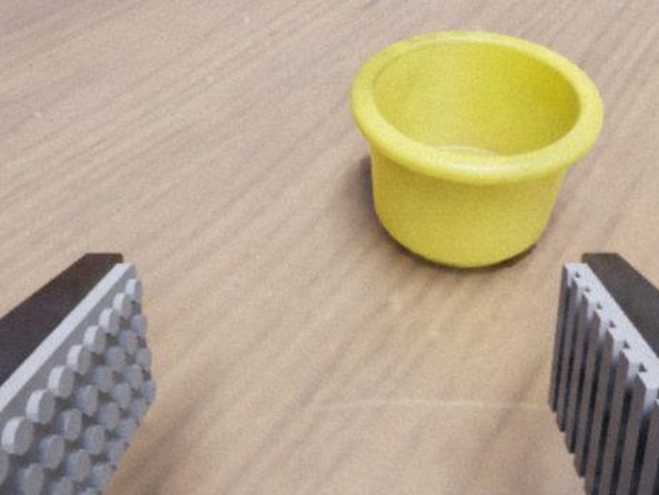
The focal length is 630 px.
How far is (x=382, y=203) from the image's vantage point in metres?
0.147

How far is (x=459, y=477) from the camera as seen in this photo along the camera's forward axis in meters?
0.115

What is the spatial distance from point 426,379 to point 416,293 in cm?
2.2

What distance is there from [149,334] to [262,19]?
0.143 meters

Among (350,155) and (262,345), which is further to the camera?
(350,155)

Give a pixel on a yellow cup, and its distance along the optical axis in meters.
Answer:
[483,168], 0.116 meters

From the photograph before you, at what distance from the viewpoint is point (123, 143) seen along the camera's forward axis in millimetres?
187

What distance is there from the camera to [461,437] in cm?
12.0

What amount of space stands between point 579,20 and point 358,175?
4.82 inches

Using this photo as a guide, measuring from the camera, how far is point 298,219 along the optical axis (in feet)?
0.532

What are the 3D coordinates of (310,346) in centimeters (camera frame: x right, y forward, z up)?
(-0.4, 13.6, -2.1)

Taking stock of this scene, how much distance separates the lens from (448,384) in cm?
12.8

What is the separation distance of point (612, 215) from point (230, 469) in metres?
0.110

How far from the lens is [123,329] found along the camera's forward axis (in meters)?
0.083

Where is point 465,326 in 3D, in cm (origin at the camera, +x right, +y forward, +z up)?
(3.0, 13.7, -1.7)

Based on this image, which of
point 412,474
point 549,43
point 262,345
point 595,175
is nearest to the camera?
point 412,474

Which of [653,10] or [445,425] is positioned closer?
[445,425]

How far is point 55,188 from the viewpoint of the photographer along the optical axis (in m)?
0.174
